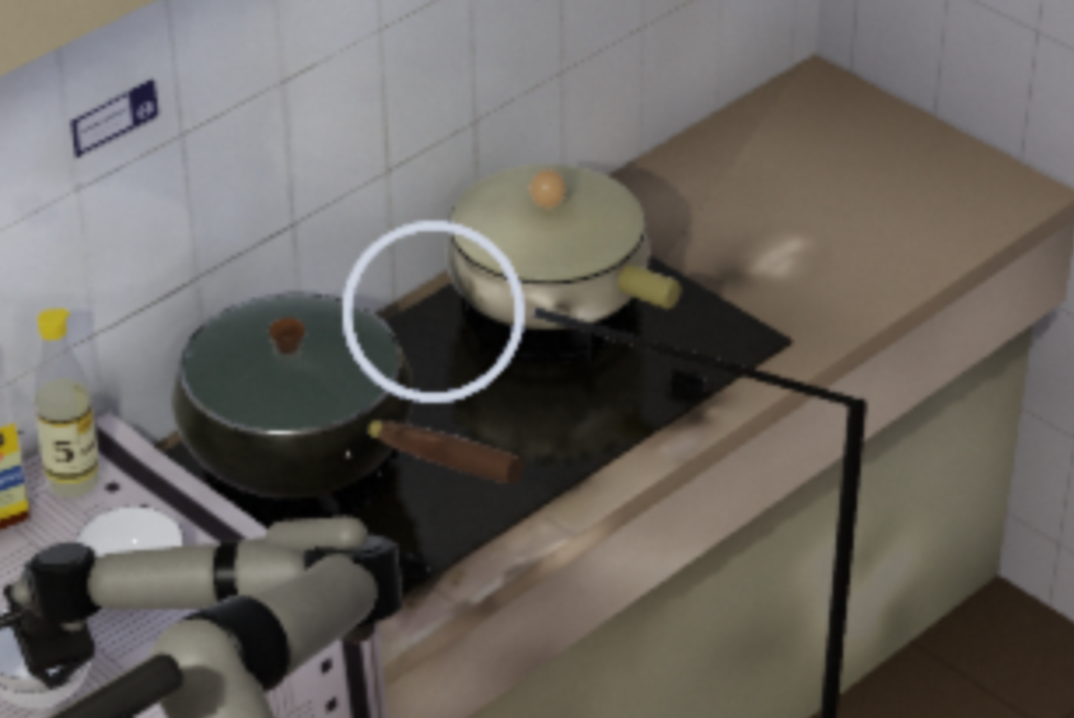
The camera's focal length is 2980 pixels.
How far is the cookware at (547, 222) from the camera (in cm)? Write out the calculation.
Actual size ≈ 14.7 cm
Endpoints: (547, 164), (547, 280)
Size in pixels = 280 - 164 = 116 px
Depth = focal length × actual size / size in pixels = 2980 × 14.7 / 116 = 377.6 cm
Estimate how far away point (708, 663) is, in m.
3.916
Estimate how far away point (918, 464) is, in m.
4.070
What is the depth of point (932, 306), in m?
3.776
